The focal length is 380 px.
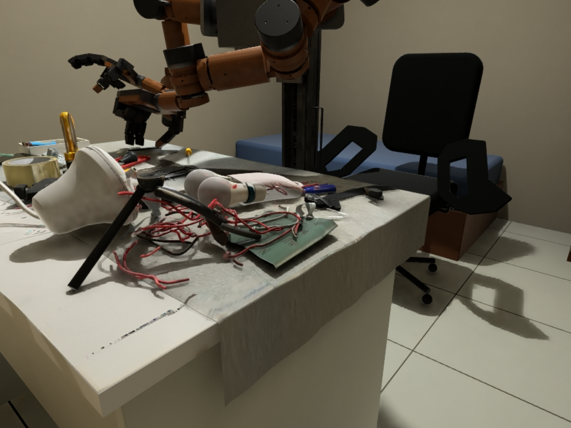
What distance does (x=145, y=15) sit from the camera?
1571mm

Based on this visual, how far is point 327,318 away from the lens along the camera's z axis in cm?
56.9

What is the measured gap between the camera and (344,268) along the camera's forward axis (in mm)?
568

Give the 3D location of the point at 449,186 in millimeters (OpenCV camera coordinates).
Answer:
(709, -119, 1623)

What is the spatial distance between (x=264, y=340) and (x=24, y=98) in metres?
2.245

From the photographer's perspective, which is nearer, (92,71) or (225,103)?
(92,71)

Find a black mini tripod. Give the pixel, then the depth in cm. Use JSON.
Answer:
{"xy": [154, 183], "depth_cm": 50.4}

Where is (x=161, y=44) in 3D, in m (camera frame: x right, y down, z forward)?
(-0.816, -1.126, 2.587)

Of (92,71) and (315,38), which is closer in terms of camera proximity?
(315,38)

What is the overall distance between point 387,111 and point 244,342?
6.068ft

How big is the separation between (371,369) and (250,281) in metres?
0.494

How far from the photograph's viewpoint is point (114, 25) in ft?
7.678

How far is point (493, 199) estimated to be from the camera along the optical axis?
56.70 inches

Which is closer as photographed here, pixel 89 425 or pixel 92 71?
pixel 89 425

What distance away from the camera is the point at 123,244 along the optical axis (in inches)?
22.07

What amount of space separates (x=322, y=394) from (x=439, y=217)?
177.3cm

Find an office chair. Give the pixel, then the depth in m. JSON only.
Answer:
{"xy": [443, 83], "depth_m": 1.823}

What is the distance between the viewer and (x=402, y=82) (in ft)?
6.430

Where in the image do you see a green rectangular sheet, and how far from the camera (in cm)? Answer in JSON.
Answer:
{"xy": [272, 258], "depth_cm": 49.0}

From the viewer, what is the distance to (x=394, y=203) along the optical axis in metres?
0.745
